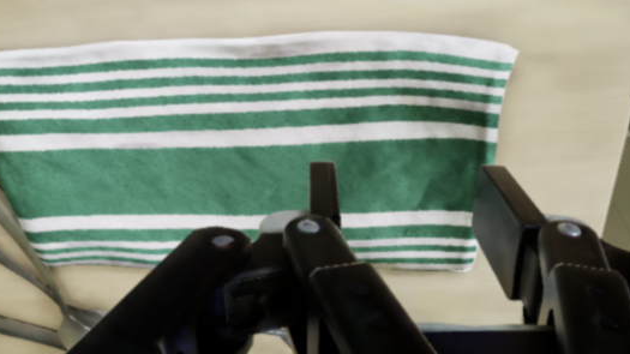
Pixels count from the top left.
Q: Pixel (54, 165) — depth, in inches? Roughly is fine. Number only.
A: 15
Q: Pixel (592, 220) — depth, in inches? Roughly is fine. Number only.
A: 15
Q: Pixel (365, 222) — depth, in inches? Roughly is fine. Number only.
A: 15
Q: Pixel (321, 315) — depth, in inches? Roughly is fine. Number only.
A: 4
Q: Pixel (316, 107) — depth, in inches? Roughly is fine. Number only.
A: 13
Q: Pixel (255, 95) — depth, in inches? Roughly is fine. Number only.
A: 13
